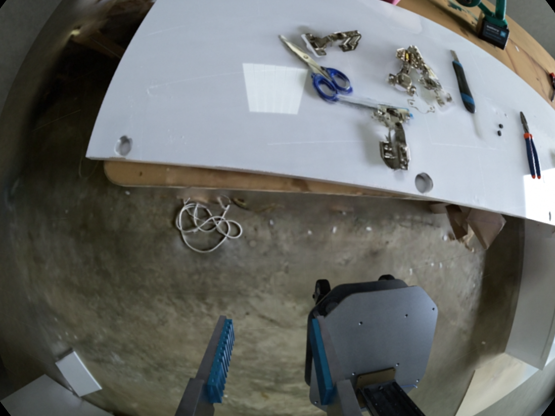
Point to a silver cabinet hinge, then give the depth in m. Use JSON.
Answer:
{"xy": [405, 67], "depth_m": 0.353}

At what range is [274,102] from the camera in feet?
1.137

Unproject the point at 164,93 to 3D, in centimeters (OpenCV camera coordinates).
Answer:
(-19.8, -20.1, 34.2)

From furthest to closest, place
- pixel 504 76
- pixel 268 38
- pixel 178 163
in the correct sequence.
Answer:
pixel 504 76
pixel 268 38
pixel 178 163

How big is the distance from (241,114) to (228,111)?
0.021m

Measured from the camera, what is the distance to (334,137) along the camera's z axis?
34.5 cm

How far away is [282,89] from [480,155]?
0.435 m

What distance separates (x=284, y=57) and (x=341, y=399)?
446 mm

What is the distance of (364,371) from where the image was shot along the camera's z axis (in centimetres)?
71.1

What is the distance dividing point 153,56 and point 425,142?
1.789 feet

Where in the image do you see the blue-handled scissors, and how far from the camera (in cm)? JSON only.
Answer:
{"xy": [320, 70], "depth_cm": 35.2}

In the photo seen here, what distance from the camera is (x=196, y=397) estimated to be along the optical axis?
61mm

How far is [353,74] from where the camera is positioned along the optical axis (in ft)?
1.172

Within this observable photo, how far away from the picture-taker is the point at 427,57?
372 millimetres

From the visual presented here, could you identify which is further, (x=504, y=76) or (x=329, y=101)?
(x=504, y=76)

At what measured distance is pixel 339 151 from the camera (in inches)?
13.52

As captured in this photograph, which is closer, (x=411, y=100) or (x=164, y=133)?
(x=164, y=133)

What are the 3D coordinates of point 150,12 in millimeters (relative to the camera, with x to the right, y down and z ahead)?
(-304, -468, 360)

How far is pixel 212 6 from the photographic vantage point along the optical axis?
1.192 ft
